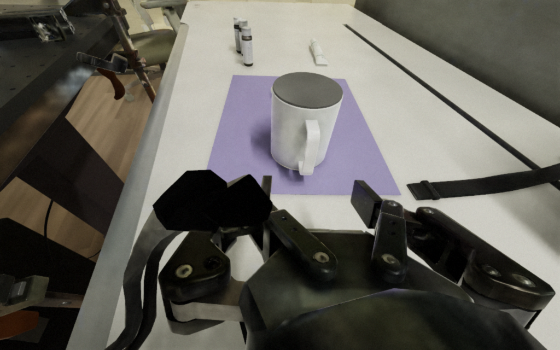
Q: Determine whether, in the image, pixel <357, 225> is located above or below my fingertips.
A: Below.
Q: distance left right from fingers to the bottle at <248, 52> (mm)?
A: Left 98 millimeters.
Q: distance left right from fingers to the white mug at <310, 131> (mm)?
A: Right 6 millimeters.
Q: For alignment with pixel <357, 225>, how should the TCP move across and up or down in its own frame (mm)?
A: Right 66 millimeters / down 71 millimeters.
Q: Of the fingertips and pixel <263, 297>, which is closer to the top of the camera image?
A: The fingertips.
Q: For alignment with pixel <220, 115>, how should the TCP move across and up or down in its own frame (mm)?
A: Left 132 millimeters / up 35 millimeters.
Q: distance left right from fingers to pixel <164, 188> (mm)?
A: Left 174 millimeters.
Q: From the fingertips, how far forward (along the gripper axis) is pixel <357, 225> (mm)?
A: 40 millimeters.
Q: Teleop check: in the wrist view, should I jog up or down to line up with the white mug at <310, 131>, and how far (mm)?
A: Up 36 millimeters.
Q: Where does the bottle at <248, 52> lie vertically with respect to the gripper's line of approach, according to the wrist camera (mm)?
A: Up 159 millimeters.
